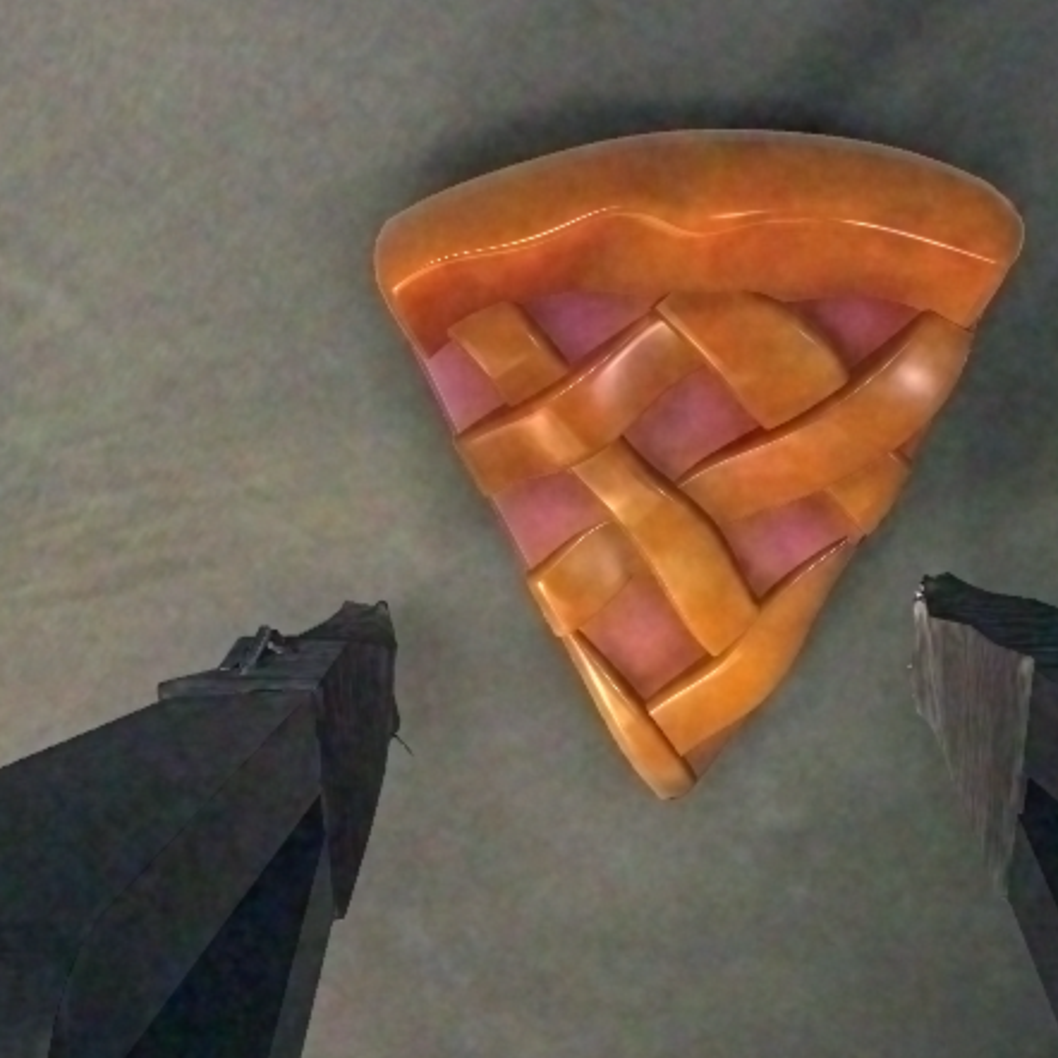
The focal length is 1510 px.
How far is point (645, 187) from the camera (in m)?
0.127
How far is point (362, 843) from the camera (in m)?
0.139
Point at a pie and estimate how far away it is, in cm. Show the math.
Position in the image: (740, 276)
Opposite edges: (502, 525), (1019, 250)
Apparent size = √((1019 − 502)² + (525 − 250)²) = 586 px
Real size ≈ 5.3 cm
Depth = focal length × real size / apparent size = 1510 × 5.3 / 586 = 13.7 cm
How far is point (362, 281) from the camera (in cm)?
15.2
